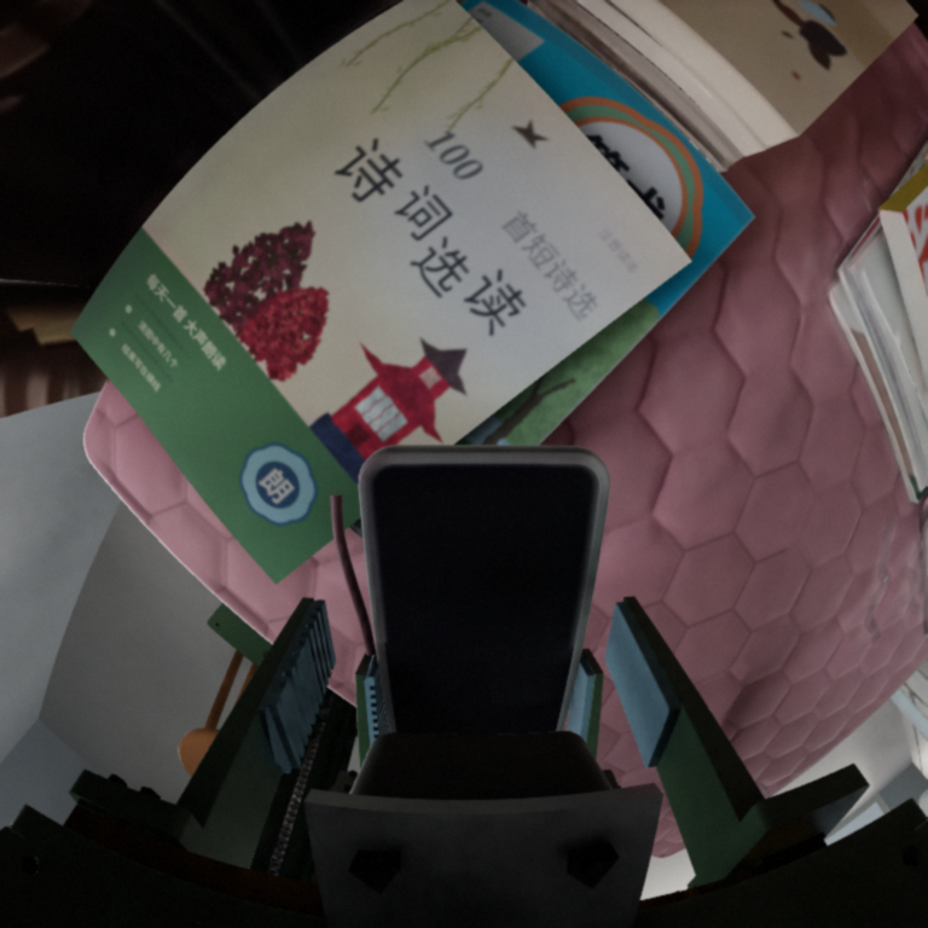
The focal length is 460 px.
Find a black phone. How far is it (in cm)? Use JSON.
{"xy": [480, 592], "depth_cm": 15.8}
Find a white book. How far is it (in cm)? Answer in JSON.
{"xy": [885, 286], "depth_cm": 19.7}
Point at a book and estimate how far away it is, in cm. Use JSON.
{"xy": [689, 105], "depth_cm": 15.9}
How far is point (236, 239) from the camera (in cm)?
17.8
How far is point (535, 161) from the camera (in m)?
0.170
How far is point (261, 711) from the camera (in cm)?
8.2
